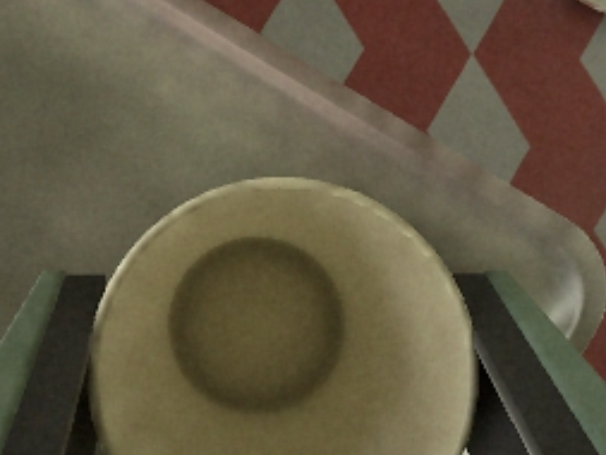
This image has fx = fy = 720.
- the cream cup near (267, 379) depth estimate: 21 cm
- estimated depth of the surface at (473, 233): 23 cm
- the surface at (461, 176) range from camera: 22 cm
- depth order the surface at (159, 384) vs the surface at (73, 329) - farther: The surface at (159, 384)
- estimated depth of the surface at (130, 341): 15 cm
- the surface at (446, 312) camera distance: 13 cm
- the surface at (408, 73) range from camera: 34 cm
